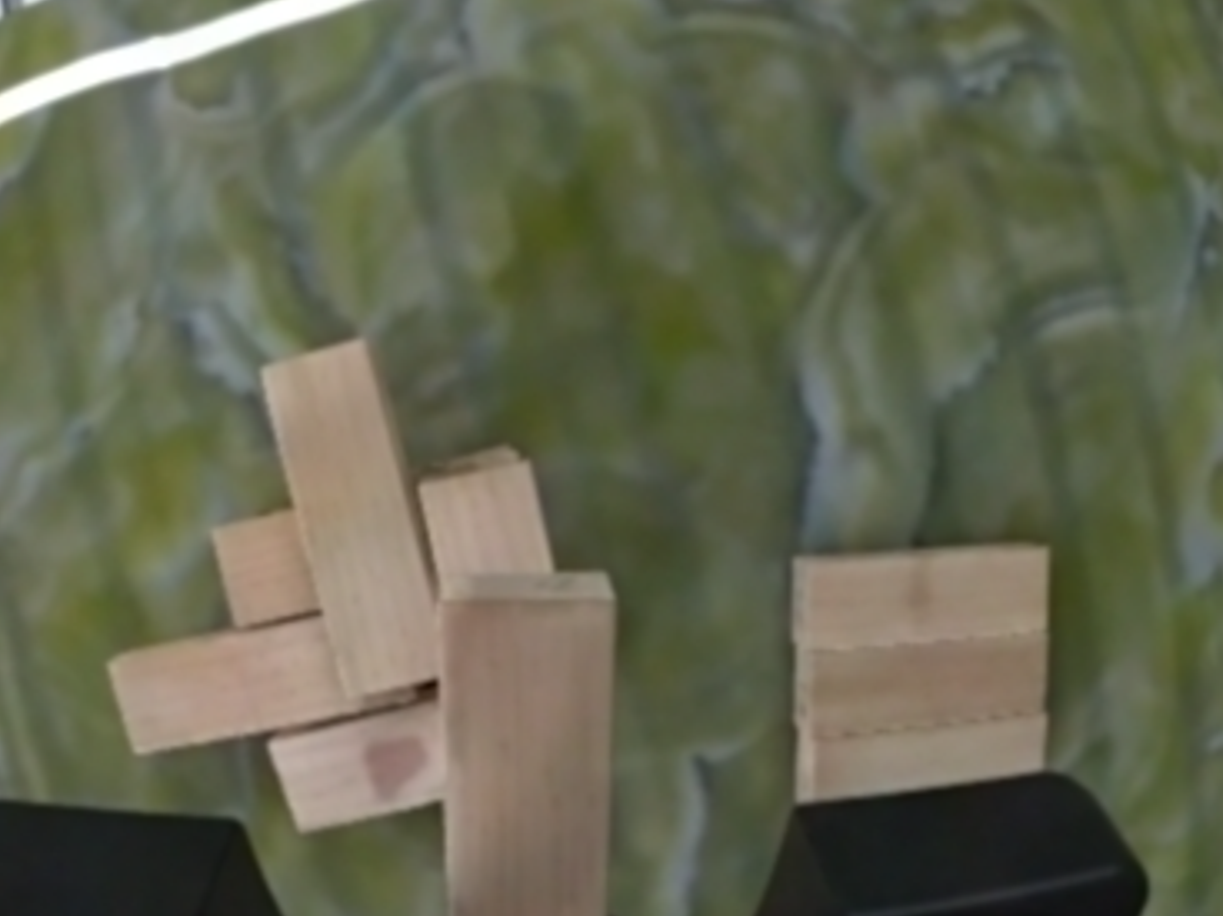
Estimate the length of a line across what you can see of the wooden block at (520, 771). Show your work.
True size ≈ 2.4 cm
Edges: (444, 771), (612, 771)
Apparent size = 612 - 444 = 168 px
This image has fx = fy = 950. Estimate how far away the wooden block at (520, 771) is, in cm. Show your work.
Distance = focal length · true size / apparent size = 950 · 2.4 / 168 = 13.6 cm
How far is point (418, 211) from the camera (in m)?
0.26
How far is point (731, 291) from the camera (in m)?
0.26
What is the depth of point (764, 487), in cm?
25.8
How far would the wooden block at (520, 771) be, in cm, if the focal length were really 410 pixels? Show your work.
Distance = focal length · true size / apparent size = 410 · 2.4 / 168 = 5.9 cm
